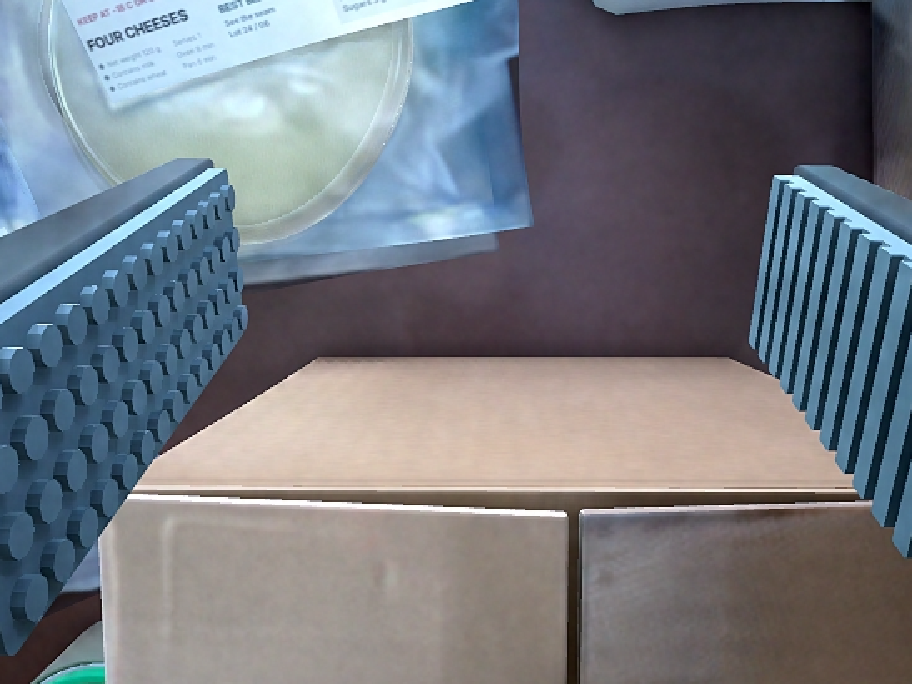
Give the end-effector-frame move to the surface at (864, 596), all three parts. Answer in a sentence.
Travel 6.5 cm right, 6.7 cm down and 1.2 cm forward.
Must the jaws be moved left so they line up with the surface at (582, 132)? Yes or no?
no
to reach the surface at (876, 75) do the jaws go right? Yes or no?
yes
what is distance of the surface at (876, 75) to the camera
Tell me briefly.
33.1 cm or so.
what's the forward distance to the surface at (582, 132) from the fingertips along the gripper's pointing direction
Tell me briefly.
24.0 cm.
